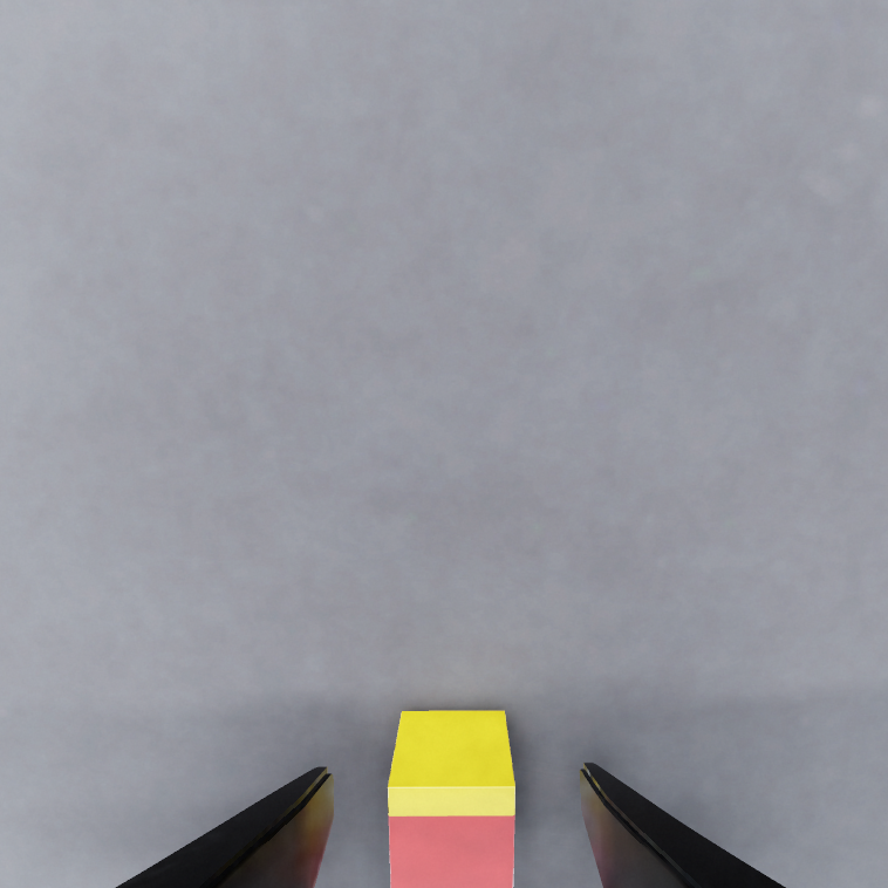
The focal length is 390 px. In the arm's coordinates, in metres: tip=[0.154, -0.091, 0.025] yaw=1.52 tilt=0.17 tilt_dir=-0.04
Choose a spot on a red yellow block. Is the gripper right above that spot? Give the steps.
Red yellow block: at (439, 847)
Spot straight below the gripper: (462, 692)
Gap right in the image ≈ -0.005 m
Gap up in the image ≈ -0.018 m
Image right, in the arm's axes = (cos(yaw), sin(yaw)) = (cos(1.52), sin(1.52)) = (0.051, 0.999)
Image up, in the arm's axes = (-sin(yaw), cos(yaw)) = (-0.999, 0.051)
Move = gap right × image right + gap up × image up = -0.005 × (0.051, 0.999) + (-0.018) × (-0.999, 0.051) = (0.018, -0.006) m
New position = tip + move = (0.154, -0.091) + (0.018, -0.006) = (0.172, -0.097) m
Distance to move = √(0.018² + (-0.006)²) = 0.019 m
Lined up (within 0.02 m)? 0.019 < 0.02, so yes
